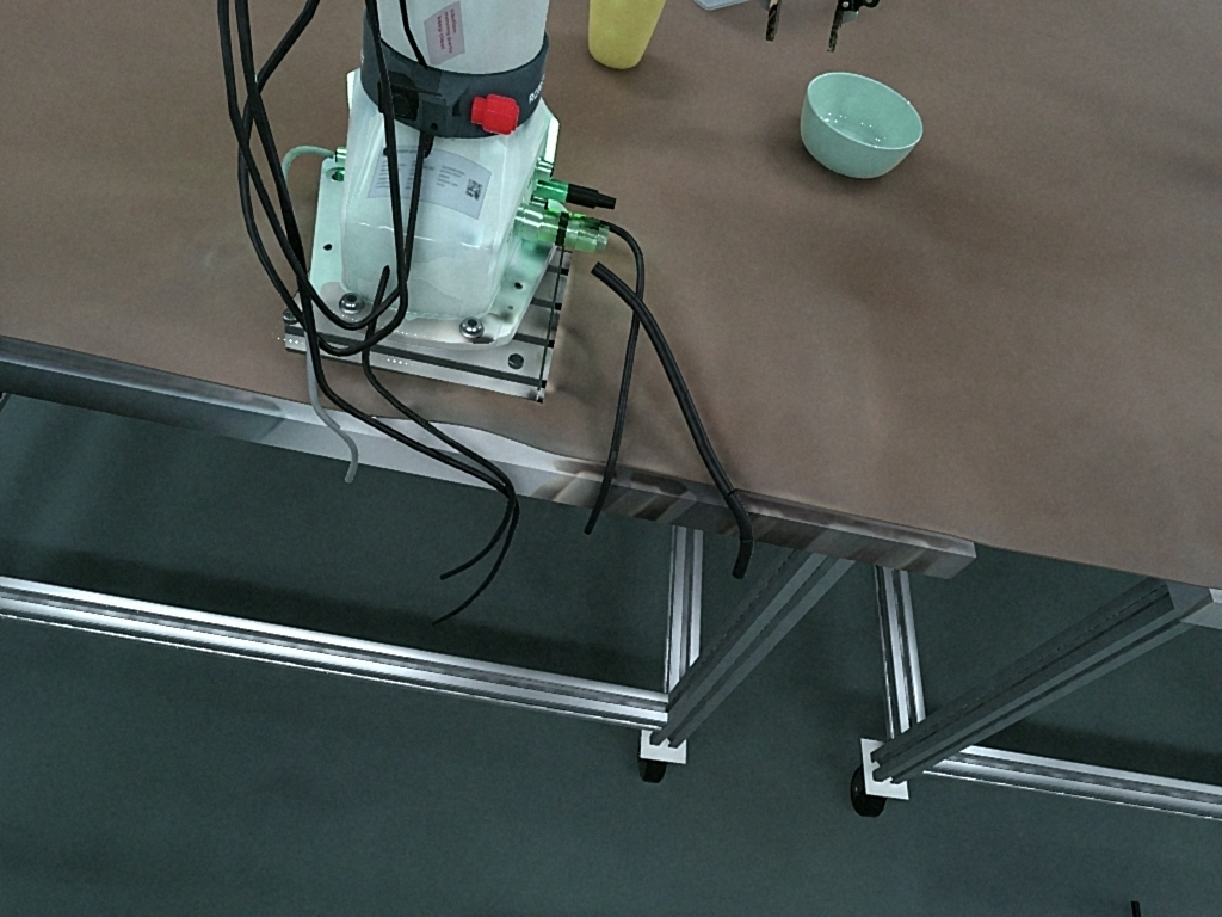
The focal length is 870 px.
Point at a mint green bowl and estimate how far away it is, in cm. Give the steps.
Location: (865, 119)
Opposite edges: (802, 108), (913, 145)
Size in pixels = √((913 - 802)² + (145 - 108)²) = 117 px
Actual size ≈ 11.1 cm
Distance from the camera = focal length × actual size / size in pixels = 870 × 11.1 / 117 = 82.5 cm
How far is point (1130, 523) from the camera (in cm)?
67.0
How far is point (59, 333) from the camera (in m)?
0.559
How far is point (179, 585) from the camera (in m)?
1.237
